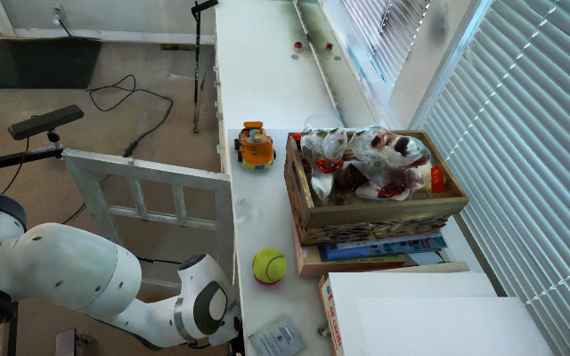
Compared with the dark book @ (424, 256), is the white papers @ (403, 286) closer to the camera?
yes
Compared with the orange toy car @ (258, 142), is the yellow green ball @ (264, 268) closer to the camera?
yes
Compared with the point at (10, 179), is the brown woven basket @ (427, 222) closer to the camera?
yes
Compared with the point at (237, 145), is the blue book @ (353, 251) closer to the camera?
yes
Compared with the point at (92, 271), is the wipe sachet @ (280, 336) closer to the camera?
no
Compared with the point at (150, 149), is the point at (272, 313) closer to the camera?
yes
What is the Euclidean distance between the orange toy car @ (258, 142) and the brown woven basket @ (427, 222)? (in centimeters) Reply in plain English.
Measured in 3D, the distance from the orange toy car @ (258, 142) to the brown woven basket @ (427, 222) is 41.5 centimetres.
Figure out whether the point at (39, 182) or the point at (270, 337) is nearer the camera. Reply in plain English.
Measured from the camera, the closer of the point at (270, 337) and the point at (39, 182) is the point at (270, 337).
